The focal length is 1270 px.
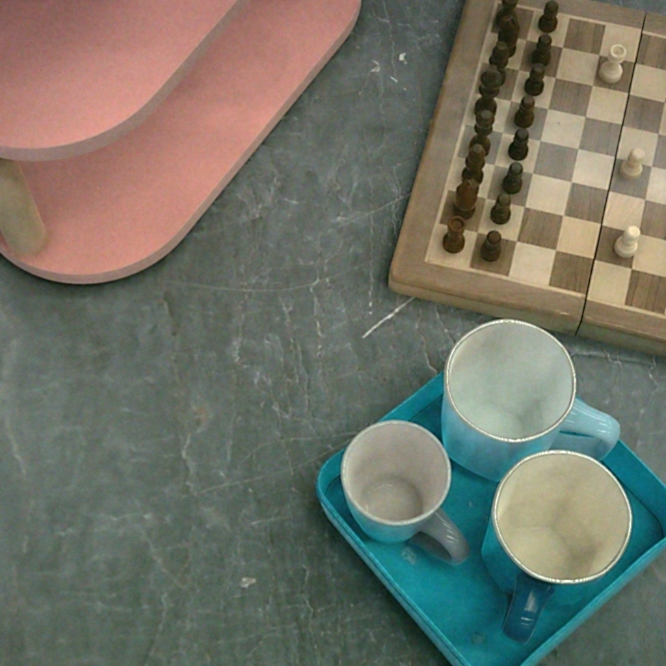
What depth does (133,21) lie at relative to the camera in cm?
83.0

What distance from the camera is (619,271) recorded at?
94.4 cm

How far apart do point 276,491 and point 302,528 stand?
0.033m

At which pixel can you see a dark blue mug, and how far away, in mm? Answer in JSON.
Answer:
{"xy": [585, 531], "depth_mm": 861}

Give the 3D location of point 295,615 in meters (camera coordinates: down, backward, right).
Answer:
(0.192, -0.866, -0.025)

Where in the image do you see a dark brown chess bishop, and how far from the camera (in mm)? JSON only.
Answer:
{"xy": [471, 167], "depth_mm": 953}

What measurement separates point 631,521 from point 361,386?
0.239 meters

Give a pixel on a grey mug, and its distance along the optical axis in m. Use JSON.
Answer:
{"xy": [393, 492], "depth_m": 0.892}

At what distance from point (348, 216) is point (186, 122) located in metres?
0.146

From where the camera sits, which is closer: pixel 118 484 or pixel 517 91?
pixel 118 484

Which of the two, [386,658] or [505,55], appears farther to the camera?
[505,55]

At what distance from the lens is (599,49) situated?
1.028 m

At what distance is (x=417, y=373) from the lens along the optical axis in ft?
3.083

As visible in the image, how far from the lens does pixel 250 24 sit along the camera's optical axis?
103.5 cm

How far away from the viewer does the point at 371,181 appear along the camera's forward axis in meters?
1.007

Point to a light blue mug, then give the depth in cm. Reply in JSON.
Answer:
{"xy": [523, 406], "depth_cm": 91.2}

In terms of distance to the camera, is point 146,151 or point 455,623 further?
point 146,151

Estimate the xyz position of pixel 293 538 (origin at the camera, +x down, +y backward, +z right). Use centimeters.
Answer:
(14.3, -88.8, -2.7)

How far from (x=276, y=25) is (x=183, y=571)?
44.6 cm

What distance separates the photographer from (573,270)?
3.098ft

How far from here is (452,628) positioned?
86.0 centimetres
